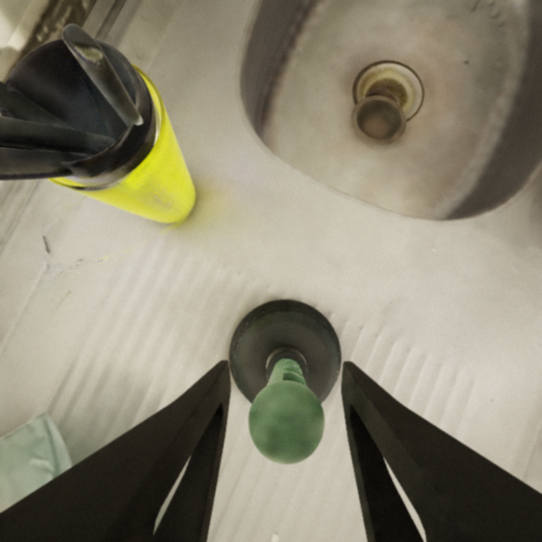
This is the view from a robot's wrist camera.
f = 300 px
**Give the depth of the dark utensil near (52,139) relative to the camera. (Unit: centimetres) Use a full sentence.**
The distance from the camera to the dark utensil near (52,139) is 14.2 centimetres.

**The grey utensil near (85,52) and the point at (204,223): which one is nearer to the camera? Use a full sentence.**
Out of the grey utensil near (85,52) and the point at (204,223), closest to the camera is the grey utensil near (85,52).

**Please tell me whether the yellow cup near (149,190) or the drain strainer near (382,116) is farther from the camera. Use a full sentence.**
Given the yellow cup near (149,190) and the drain strainer near (382,116), the farther one from the lens is the drain strainer.

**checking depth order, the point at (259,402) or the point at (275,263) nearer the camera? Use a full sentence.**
In the depth comparison of the point at (259,402) and the point at (275,263), the closer one is the point at (259,402).

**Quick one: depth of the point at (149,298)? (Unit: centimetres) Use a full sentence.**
From the viewpoint of this photo, the point at (149,298) is 26.4 centimetres away.

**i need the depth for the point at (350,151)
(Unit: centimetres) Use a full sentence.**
Seen from the camera, the point at (350,151) lies at a depth of 38.4 centimetres.

